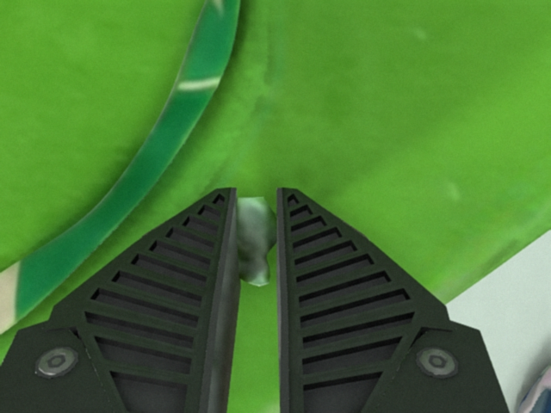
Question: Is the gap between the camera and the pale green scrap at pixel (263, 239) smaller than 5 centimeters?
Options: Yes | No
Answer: No

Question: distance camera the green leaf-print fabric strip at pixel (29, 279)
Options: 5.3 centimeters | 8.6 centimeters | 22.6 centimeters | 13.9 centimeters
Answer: 13.9 centimeters

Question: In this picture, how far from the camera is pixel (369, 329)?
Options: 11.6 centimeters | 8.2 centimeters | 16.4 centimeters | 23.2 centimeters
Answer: 8.2 centimeters

